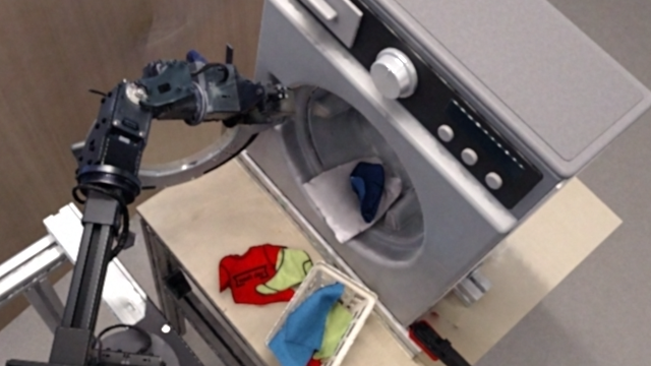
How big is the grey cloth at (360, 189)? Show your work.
Physical span ≈ 11.6 cm
Edges: (322, 214), (389, 171)
Span in pixels = √((389 - 322)² + (214 - 171)²) = 80 px
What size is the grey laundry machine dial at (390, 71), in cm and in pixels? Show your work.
Physical span ≈ 5.0 cm
Edges: (376, 57), (411, 93)
Span in pixels = √((411 - 376)² + (93 - 57)²) = 50 px
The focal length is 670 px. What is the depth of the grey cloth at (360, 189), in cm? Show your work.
Distance = focal length × physical span / span in pixels = 670 × 11.6 / 80 = 97.2 cm
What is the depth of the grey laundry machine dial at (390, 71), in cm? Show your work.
Distance = focal length × physical span / span in pixels = 670 × 5.0 / 50 = 67.0 cm
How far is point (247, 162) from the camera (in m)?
1.02
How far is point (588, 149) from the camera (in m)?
0.57
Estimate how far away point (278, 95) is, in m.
0.60
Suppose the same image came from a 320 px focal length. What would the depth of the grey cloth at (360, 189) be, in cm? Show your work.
Distance = focal length × physical span / span in pixels = 320 × 11.6 / 80 = 46.4 cm
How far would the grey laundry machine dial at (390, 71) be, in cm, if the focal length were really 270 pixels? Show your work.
Distance = focal length × physical span / span in pixels = 270 × 5.0 / 50 = 27.0 cm
